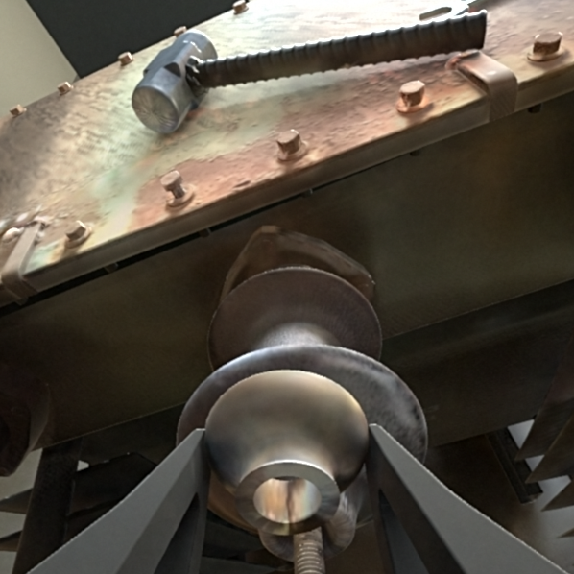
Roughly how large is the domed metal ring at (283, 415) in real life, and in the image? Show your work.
Physical span ≈ 3.6 cm
Edges: (246, 378), (334, 514)
Span in pixels = √((334 - 246)² + (514 - 378)²) = 162 px
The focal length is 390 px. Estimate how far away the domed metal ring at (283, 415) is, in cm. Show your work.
Depth = focal length · physical span / span in pixels = 390 · 3.6 / 162 = 8.7 cm
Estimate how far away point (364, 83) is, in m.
0.319
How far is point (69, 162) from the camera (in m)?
0.411
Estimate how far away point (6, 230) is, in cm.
36.3
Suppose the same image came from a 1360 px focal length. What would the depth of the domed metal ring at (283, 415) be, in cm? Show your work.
Depth = focal length · physical span / span in pixels = 1360 · 3.6 / 162 = 30.2 cm
